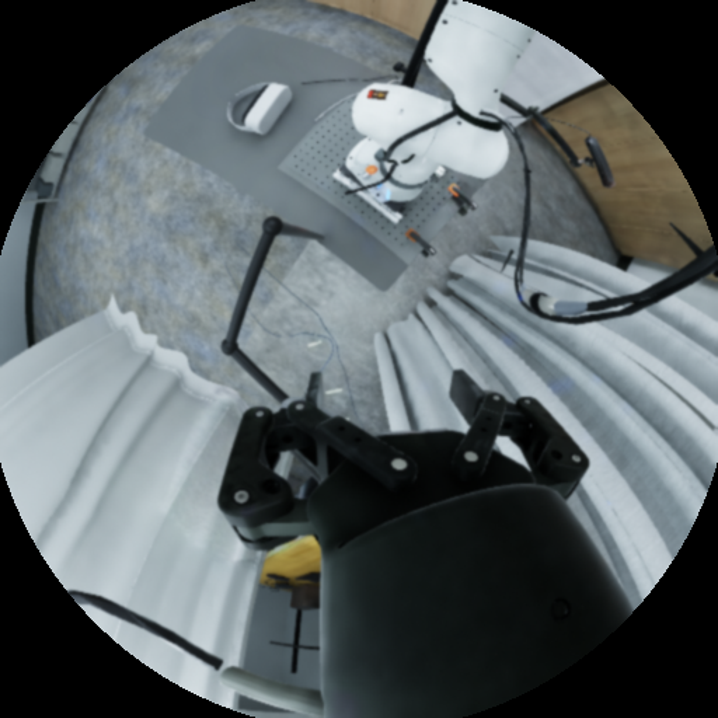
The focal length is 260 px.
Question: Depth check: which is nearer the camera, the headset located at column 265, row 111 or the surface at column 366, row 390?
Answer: the headset located at column 265, row 111

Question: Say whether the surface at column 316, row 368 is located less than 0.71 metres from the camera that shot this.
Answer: no

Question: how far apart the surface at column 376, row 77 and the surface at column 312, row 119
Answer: 0.27 metres

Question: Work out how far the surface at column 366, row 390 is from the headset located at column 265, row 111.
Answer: 1.70 metres

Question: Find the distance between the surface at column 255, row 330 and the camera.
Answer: 1.63 metres

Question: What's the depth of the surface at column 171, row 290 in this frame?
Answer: 1.49 metres

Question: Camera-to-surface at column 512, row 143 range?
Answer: 1.07 metres

